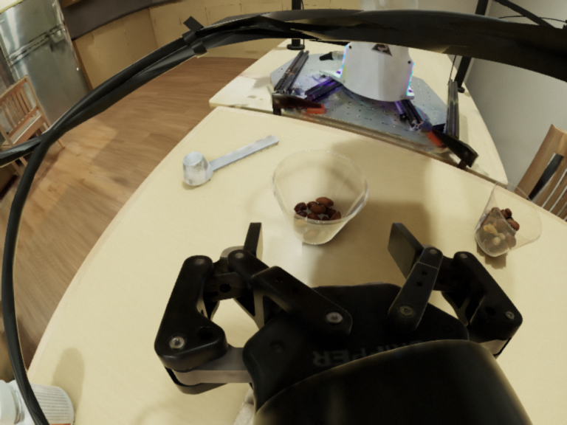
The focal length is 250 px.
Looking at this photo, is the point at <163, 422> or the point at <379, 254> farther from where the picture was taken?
the point at <379, 254>
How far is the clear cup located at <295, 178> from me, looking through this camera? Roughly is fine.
about 10 in
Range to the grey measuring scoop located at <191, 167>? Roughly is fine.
about 11 in
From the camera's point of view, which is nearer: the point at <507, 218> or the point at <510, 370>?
the point at <510, 370>
